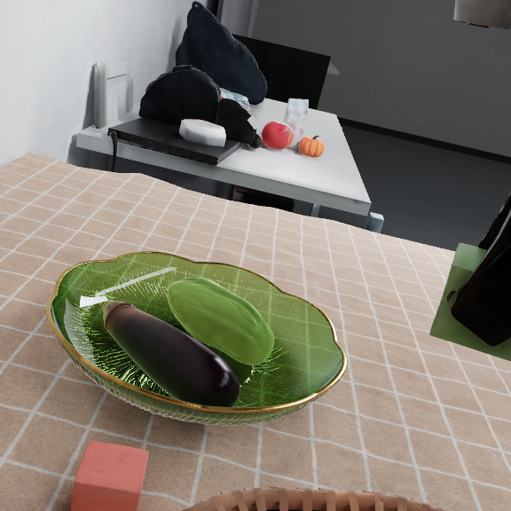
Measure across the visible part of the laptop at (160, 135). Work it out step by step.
True size ≈ 23.9 cm
Edge pixels: (119, 124), (230, 154)
Apparent size = √((230 - 119)² + (154 - 124)²) = 115 px
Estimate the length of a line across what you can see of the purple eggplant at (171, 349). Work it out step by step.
True size ≈ 4.1 cm
Edge pixels: (152, 379), (183, 332)
Apparent size = √((183 - 152)² + (379 - 332)²) = 56 px
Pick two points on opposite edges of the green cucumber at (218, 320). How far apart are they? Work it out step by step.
True size ≈ 4.9 cm
Edge pixels: (205, 343), (234, 293)
Apparent size = √((234 - 205)² + (343 - 293)²) = 58 px
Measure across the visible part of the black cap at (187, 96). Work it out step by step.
True size ≈ 23.6 cm
Edge pixels: (148, 86), (249, 112)
Apparent size = √((249 - 148)² + (112 - 86)²) = 104 px
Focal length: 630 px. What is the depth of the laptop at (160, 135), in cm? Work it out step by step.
Depth = focal length · true size / apparent size = 630 · 23.9 / 115 = 130.9 cm
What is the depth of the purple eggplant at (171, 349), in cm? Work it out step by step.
Depth = focal length · true size / apparent size = 630 · 4.1 / 56 = 46.1 cm
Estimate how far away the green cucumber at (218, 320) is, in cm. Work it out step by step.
Depth = focal length · true size / apparent size = 630 · 4.9 / 58 = 53.2 cm
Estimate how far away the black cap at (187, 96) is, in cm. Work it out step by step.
Depth = focal length · true size / apparent size = 630 · 23.6 / 104 = 143.0 cm
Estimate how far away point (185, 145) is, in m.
1.266
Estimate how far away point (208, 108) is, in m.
1.398
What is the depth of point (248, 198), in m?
1.517
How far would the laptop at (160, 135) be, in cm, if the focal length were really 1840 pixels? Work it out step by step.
Depth = focal length · true size / apparent size = 1840 · 23.9 / 115 = 382.4 cm
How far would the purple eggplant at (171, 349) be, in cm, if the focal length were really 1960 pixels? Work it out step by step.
Depth = focal length · true size / apparent size = 1960 · 4.1 / 56 = 143.5 cm
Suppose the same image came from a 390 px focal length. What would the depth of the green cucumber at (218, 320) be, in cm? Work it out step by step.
Depth = focal length · true size / apparent size = 390 · 4.9 / 58 = 32.9 cm
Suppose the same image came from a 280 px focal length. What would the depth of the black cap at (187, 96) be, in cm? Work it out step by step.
Depth = focal length · true size / apparent size = 280 · 23.6 / 104 = 63.5 cm
